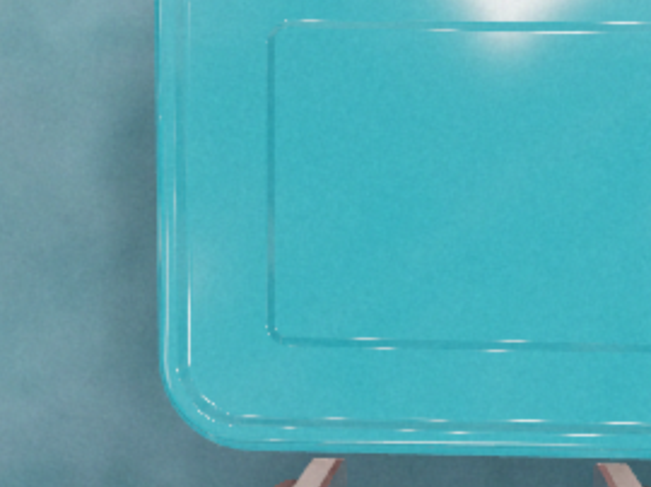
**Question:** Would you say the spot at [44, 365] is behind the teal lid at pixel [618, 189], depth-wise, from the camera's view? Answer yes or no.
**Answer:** yes

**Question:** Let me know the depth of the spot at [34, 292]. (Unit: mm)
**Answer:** Its depth is about 204 millimetres.

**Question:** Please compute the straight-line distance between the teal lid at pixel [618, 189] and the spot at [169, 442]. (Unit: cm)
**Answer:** approx 13.5 centimetres

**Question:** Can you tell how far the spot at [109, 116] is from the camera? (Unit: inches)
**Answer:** Around 7.9 inches.

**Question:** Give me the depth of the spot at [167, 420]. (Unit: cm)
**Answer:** 19.4 centimetres, roughly.

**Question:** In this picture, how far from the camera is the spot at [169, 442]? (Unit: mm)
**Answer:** It's roughly 194 millimetres from the lens.

